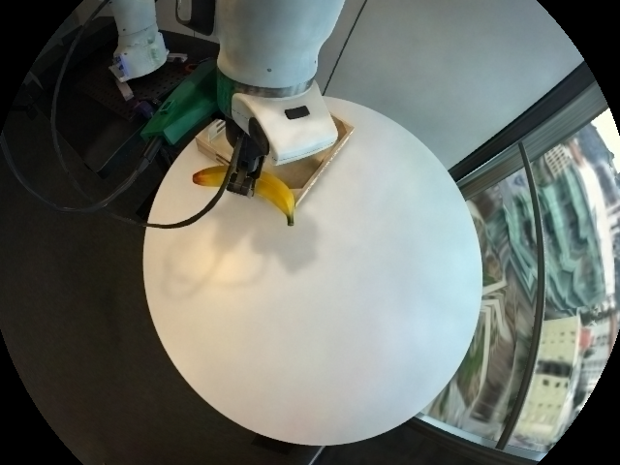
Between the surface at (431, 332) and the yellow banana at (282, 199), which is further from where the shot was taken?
the surface at (431, 332)
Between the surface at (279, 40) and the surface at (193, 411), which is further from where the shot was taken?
the surface at (193, 411)
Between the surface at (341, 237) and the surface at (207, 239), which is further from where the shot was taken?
the surface at (341, 237)
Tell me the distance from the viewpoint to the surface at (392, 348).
about 45.6 centimetres
